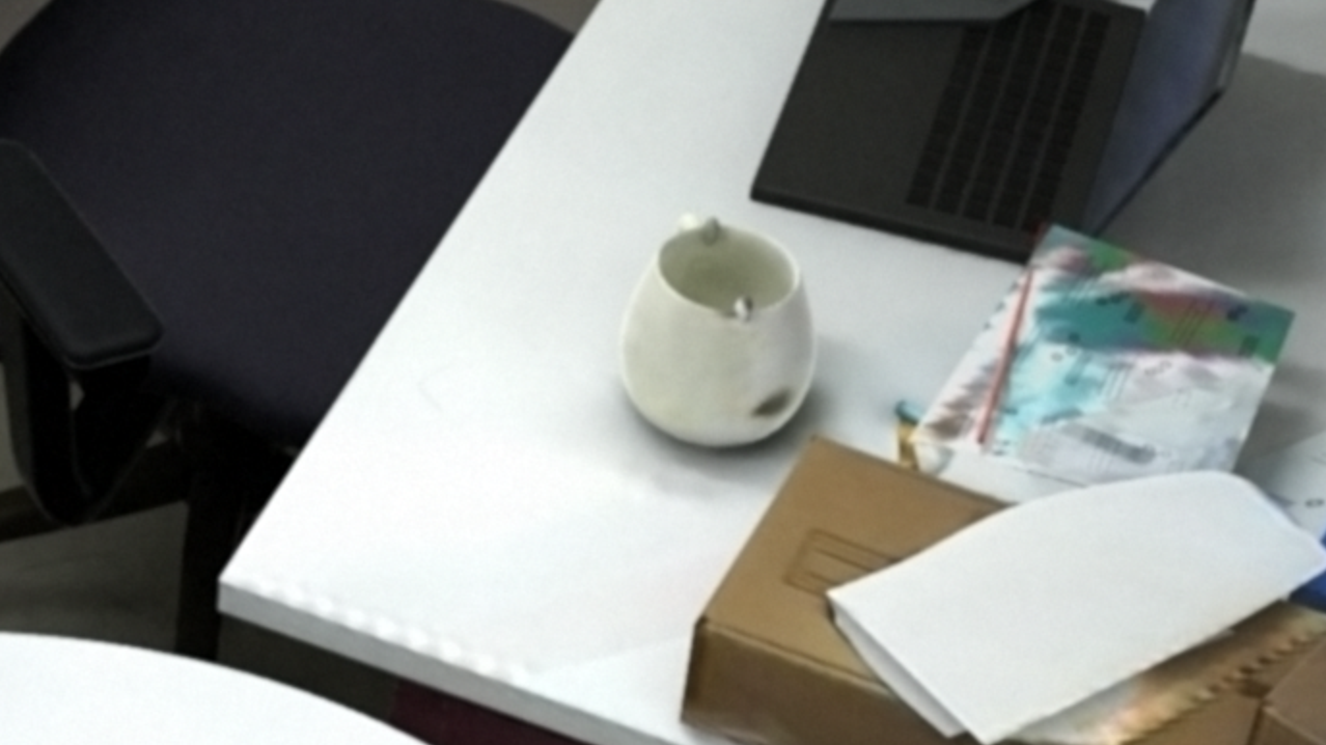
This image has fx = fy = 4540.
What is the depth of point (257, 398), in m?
3.14
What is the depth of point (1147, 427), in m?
2.72
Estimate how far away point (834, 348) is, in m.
2.84
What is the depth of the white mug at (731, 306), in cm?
277.8
